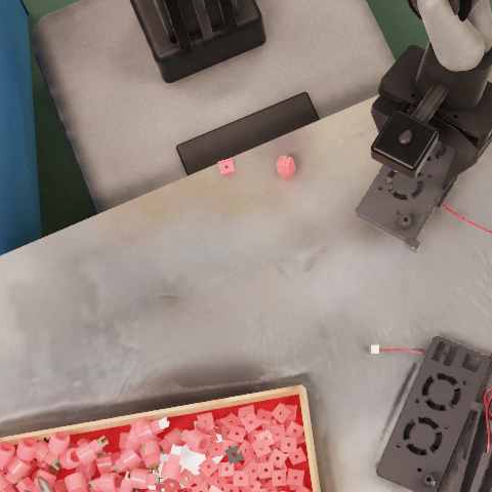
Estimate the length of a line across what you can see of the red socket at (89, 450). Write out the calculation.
Actual size: about 3.1 cm
Opposite edges: (79, 458), (106, 439)
Apparent size = sqrt((106 - 79)^2 + (458 - 439)^2) = 33 px
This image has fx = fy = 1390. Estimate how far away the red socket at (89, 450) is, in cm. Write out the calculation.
Depth = focal length * actual size / apparent size = 1390 * 3.1 / 33 = 130.6 cm
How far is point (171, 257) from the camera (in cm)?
131.9
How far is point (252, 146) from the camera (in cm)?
192.7
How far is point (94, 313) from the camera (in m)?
1.313
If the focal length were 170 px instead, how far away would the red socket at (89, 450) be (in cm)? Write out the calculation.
Depth = focal length * actual size / apparent size = 170 * 3.1 / 33 = 16.0 cm
